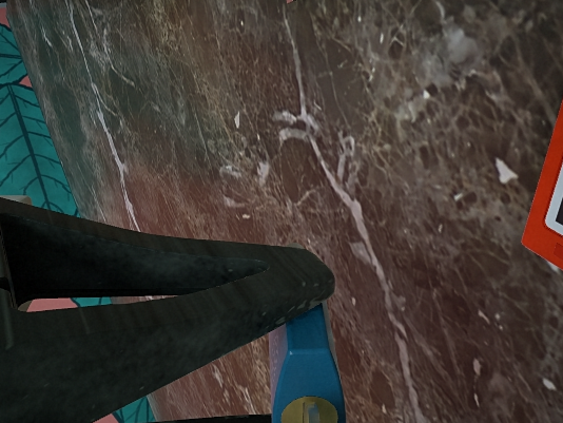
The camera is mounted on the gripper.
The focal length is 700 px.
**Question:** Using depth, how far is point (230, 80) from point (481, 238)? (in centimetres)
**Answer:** 16.4

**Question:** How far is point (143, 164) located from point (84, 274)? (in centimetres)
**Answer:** 33.9

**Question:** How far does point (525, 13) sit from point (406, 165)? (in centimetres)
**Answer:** 7.0

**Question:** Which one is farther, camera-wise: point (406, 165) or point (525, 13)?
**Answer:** point (406, 165)

